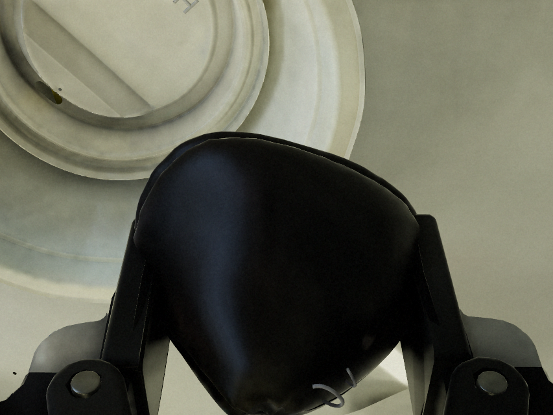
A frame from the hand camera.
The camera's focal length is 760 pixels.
In this image, which is closer: point column 73, row 358 or point column 552, row 118?
Options: point column 73, row 358 | point column 552, row 118
point column 73, row 358

distance camera point column 148, row 207
Options: 13.9 cm | 53.6 cm | 105.3 cm | 27.2 cm
13.9 cm

Distance between point column 552, row 118 and point column 235, row 204 please
Options: 33.5 cm | 17.4 cm
17.4 cm

Estimate how far from the lens point column 235, row 204 is.
Options: 7.4 cm | 4.3 cm | 12.8 cm | 22.2 cm
12.8 cm

From where this photo was taken, how far away is point column 421, row 248?
Options: 1.8 cm | 3.6 cm | 7.1 cm | 14.2 cm
14.2 cm

From the camera, how far is point column 172, row 353?
Options: 18.2 cm | 34.4 cm
34.4 cm

